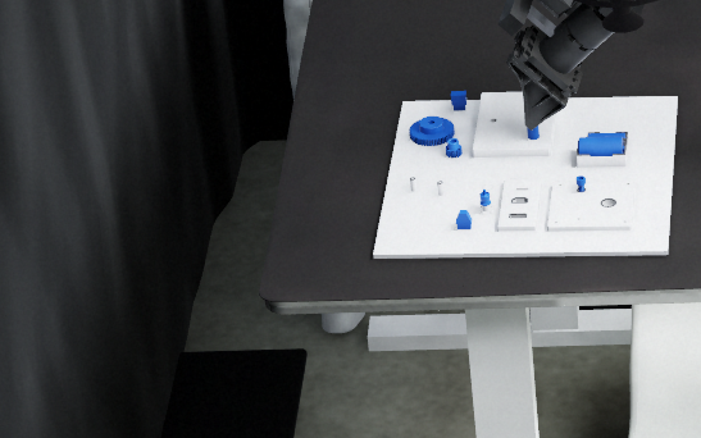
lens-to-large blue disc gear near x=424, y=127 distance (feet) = 14.9
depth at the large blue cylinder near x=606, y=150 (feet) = 14.5
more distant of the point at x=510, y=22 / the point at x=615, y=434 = point at x=615, y=434
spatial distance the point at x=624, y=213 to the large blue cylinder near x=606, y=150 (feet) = 0.4
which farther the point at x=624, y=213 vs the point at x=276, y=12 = point at x=276, y=12
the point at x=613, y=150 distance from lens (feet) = 14.5
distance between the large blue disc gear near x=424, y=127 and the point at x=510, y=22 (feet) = 0.8
